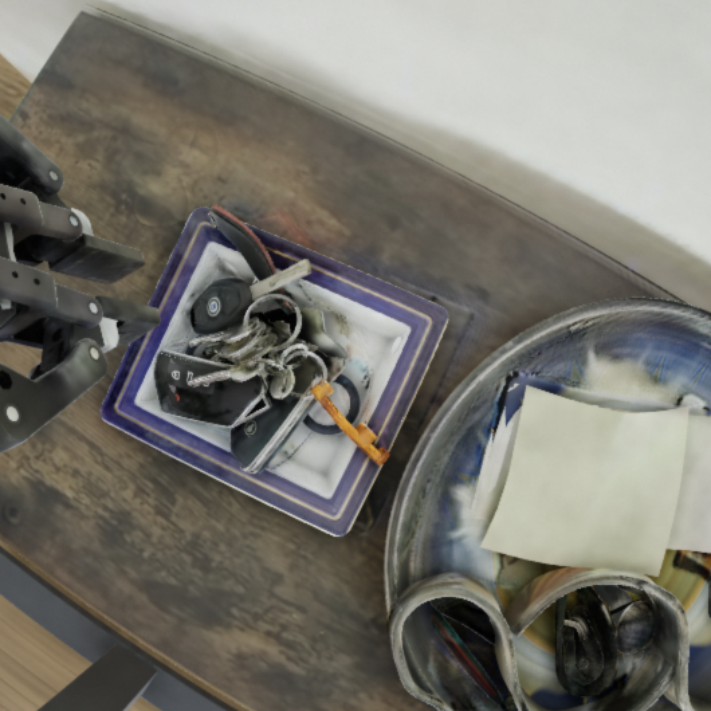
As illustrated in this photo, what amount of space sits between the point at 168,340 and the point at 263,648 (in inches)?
7.92

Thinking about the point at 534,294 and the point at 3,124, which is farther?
the point at 534,294

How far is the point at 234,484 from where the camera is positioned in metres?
0.39

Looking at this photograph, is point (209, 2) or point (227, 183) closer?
point (209, 2)

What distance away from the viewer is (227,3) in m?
0.37

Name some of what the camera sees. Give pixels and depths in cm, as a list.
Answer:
- black car key (231, 307): 39.0 cm
- pale yellow paper note (617, 502): 39.6 cm

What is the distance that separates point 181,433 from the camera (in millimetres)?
398

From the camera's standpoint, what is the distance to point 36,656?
1155mm

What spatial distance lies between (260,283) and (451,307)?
0.386 ft

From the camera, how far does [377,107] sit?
16.70 inches

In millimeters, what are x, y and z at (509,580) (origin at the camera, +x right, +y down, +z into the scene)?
(94, 133, 402)

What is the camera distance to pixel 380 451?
1.282 ft

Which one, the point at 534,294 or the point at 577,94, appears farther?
the point at 534,294

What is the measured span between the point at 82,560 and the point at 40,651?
942 mm

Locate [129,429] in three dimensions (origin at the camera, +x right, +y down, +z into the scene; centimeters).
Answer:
(-13.1, 4.5, 39.7)

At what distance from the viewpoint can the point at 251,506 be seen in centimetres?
41.9

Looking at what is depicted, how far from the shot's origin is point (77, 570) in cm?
41.8

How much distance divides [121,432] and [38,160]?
231 millimetres
